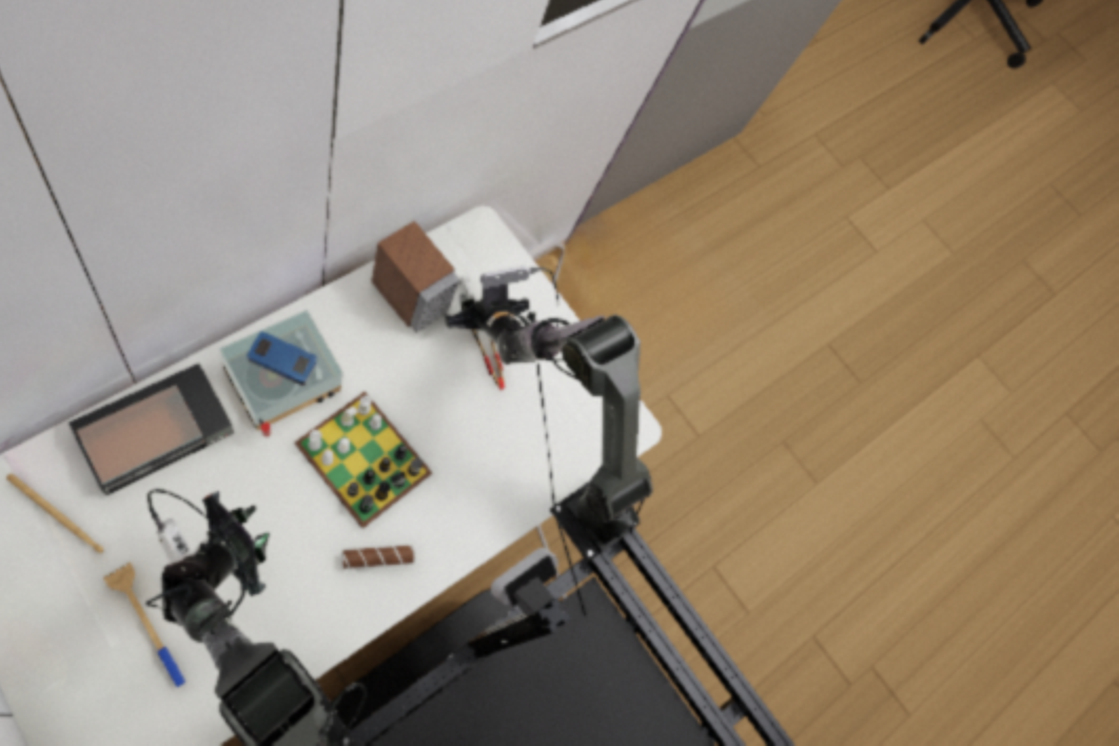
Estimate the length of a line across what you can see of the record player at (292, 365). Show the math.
Real size ≈ 17.7 cm
Edge pixels: (238, 395), (328, 346)
Size in pixels = sqrt((328 - 238)^2 + (395 - 346)^2) = 102 px
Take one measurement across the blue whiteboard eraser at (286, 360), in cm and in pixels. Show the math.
Real size ≈ 11.0 cm
Edge pixels: (253, 345), (311, 372)
Size in pixels = sqrt((311 - 253)^2 + (372 - 345)^2) = 64 px
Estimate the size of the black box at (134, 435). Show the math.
Real size ≈ 23.3 cm
Edge pixels: (86, 459), (216, 395)
Size in pixels = sqrt((216 - 86)^2 + (459 - 395)^2) = 145 px
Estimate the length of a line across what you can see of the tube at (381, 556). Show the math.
Real size ≈ 12.1 cm
Edge pixels: (343, 559), (415, 554)
Size in pixels = sqrt((415 - 343)^2 + (559 - 554)^2) = 72 px
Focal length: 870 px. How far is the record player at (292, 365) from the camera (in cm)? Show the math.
Depth = focal length * real size / size in pixels = 870 * 17.7 / 102 = 151.0 cm
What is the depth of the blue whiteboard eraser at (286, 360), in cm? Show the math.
Depth = focal length * real size / size in pixels = 870 * 11.0 / 64 = 149.5 cm
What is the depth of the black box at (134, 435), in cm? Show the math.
Depth = focal length * real size / size in pixels = 870 * 23.3 / 145 = 139.8 cm
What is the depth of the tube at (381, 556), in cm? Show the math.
Depth = focal length * real size / size in pixels = 870 * 12.1 / 72 = 146.2 cm
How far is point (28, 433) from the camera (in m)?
1.50
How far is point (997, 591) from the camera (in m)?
2.49
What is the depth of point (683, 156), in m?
2.79
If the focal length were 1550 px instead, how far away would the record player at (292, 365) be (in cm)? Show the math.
Depth = focal length * real size / size in pixels = 1550 * 17.7 / 102 = 269.0 cm
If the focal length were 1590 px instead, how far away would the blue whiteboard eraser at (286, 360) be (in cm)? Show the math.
Depth = focal length * real size / size in pixels = 1590 * 11.0 / 64 = 273.3 cm
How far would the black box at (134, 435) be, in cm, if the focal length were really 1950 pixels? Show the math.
Depth = focal length * real size / size in pixels = 1950 * 23.3 / 145 = 313.3 cm
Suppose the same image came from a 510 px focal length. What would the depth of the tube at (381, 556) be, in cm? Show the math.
Depth = focal length * real size / size in pixels = 510 * 12.1 / 72 = 85.7 cm
